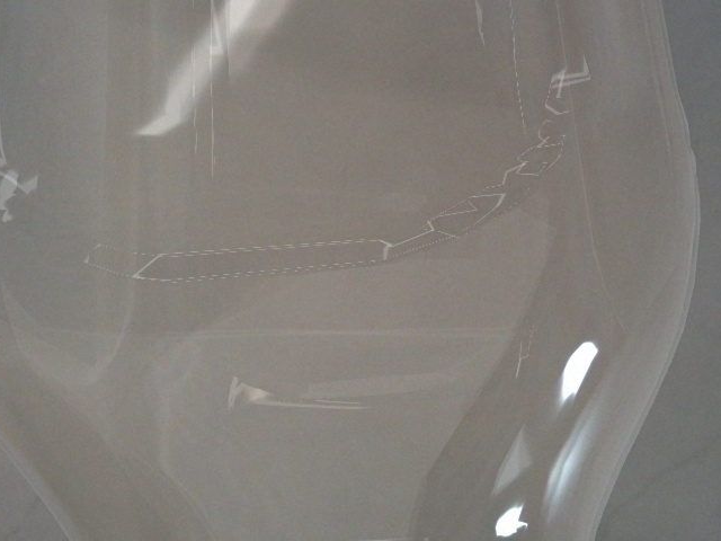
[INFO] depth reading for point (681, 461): 0.181 meters
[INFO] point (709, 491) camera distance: 0.180 meters
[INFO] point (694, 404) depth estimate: 0.181 meters
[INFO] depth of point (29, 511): 0.225 meters
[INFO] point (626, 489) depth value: 0.184 meters
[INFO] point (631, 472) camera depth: 0.184 meters
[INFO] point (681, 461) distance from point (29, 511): 0.151 meters
